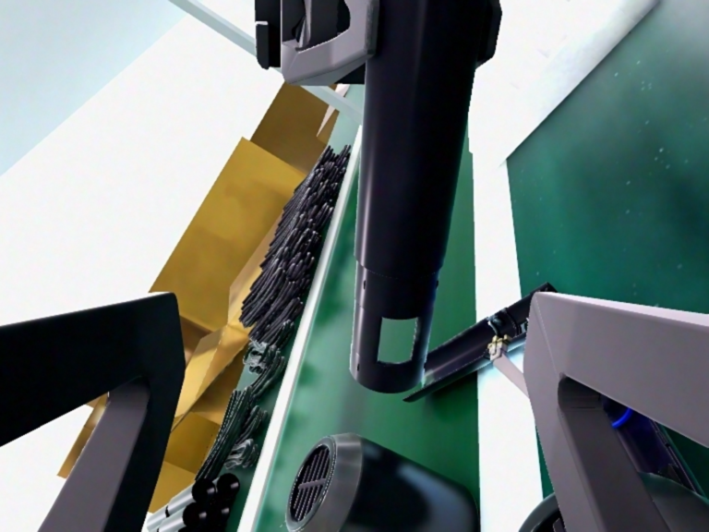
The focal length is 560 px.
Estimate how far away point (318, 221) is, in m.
1.23
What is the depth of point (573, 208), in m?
0.42
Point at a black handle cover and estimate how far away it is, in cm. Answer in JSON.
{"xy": [404, 151], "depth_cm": 18.1}
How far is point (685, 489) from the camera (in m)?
0.14
